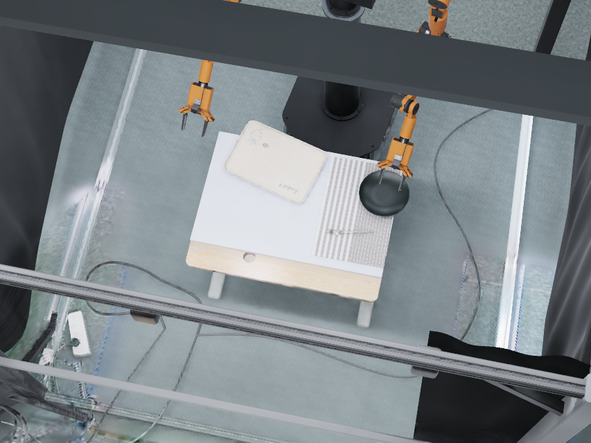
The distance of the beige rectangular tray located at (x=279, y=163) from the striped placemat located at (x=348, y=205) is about 1.1 ft.
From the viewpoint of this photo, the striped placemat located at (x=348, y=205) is 14.3 ft away.
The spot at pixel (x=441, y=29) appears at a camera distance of 12.6 ft.
